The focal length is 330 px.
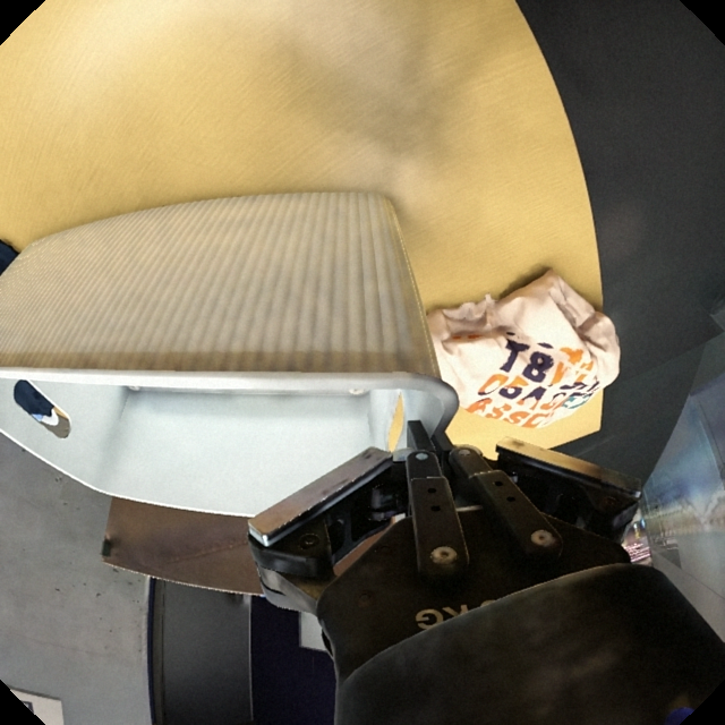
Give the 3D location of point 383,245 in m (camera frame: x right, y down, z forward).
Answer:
(0.011, -0.061, 0.166)

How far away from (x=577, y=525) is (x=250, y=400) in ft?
1.297

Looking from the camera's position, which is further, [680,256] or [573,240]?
[680,256]

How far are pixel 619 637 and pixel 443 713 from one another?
2.3 cm

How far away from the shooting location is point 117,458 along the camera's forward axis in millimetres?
351

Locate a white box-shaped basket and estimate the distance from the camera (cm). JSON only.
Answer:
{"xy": [295, 296], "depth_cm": 13.8}

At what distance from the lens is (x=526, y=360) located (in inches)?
11.43

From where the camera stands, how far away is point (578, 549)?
0.213ft

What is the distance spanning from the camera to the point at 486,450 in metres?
0.638

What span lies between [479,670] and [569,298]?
0.329 m

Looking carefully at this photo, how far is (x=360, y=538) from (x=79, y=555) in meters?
0.738

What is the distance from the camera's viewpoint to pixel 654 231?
3.053 feet

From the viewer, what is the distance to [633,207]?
2.841 feet

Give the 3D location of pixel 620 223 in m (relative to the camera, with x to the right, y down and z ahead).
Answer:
(1.000, -0.538, 0.934)

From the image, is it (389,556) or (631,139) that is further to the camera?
(631,139)

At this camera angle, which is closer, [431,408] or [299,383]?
[299,383]

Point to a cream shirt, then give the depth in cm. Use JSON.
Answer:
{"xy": [539, 381], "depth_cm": 29.0}

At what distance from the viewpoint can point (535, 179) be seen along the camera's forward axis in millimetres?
197

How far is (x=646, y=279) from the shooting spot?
3.747 ft
